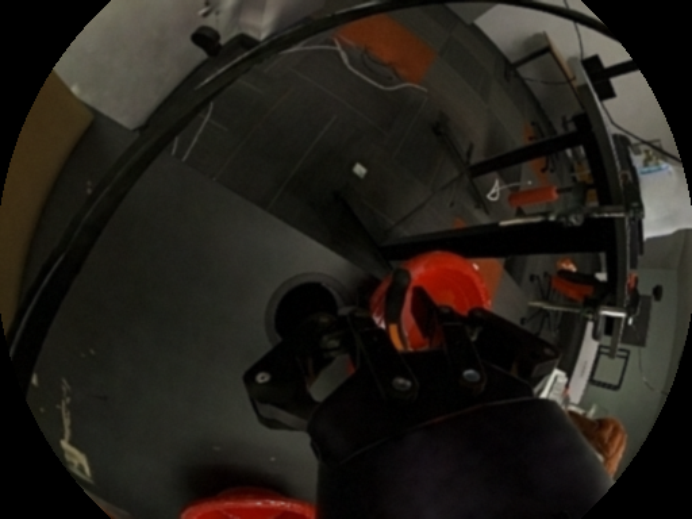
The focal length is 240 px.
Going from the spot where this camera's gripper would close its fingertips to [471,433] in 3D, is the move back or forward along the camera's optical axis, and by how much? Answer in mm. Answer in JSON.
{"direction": "back", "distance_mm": 139}

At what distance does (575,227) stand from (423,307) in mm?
417

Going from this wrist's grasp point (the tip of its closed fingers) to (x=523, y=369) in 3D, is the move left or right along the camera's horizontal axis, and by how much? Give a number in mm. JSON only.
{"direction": "right", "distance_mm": 44}

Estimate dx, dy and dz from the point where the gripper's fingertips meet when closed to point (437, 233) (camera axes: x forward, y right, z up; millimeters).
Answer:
(516, 243, 107)

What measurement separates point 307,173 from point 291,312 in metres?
0.77

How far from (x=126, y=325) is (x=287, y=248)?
0.550ft

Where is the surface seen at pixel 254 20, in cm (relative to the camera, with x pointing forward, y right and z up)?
(65.1, -41.4, 108.3)

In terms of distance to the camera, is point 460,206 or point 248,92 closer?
point 248,92

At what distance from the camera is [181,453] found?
15.2cm

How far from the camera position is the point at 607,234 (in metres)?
0.23

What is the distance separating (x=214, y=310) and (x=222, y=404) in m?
0.09

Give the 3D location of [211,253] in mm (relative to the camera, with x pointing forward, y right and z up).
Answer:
(176, -110, 5)

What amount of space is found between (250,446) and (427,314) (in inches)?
8.81

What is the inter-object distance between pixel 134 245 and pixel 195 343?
100 mm

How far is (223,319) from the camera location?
7.09 inches

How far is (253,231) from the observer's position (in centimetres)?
19.0

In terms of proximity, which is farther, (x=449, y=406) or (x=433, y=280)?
(x=433, y=280)

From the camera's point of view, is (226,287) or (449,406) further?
(226,287)

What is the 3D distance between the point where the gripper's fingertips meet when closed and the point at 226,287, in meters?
0.13

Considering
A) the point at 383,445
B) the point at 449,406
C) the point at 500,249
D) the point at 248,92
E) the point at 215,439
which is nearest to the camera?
the point at 383,445

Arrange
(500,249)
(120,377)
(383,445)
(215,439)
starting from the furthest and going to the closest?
(500,249) > (215,439) > (120,377) > (383,445)

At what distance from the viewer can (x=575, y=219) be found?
0.706ft

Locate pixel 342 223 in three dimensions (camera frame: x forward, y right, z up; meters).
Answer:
(0.998, -0.014, 0.149)

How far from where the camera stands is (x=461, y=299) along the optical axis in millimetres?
242

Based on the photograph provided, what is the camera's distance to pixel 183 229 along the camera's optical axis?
0.546 feet

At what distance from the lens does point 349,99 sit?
1.01 m

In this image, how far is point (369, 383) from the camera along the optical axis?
0.251 feet
